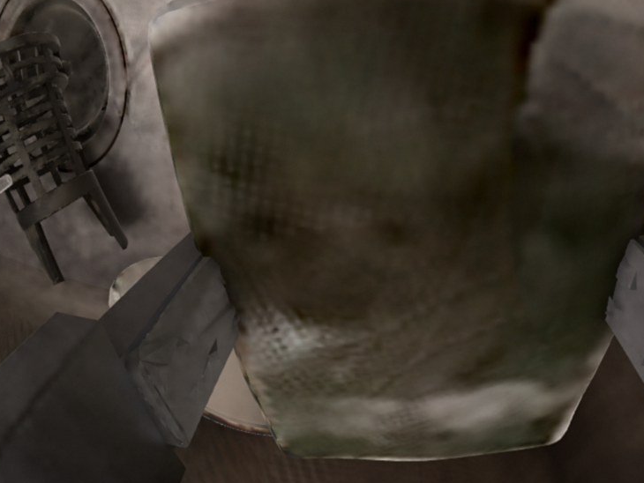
I need to know which is nearer the camera, the dark grey cage filter at (87, 178) or point (466, 118). Answer in JSON. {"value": "point (466, 118)"}
What distance separates point (444, 436) from the camera (millimeters)? Answer in JSON. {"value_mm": 76}
Find the depth of point (129, 149). [millimeters] Answer in JSON. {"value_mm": 203}
Looking at this photo, what's the depth of point (199, 404) (millimeters)? Answer in JSON. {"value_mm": 50}
What is the distance between the camera and point (41, 43) (millimeters)? Answer in JSON. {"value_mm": 159}
Tell me the distance between the dark grey cage filter at (87, 178) and point (466, 118). [millimeters] Answer in JSON. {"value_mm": 204}
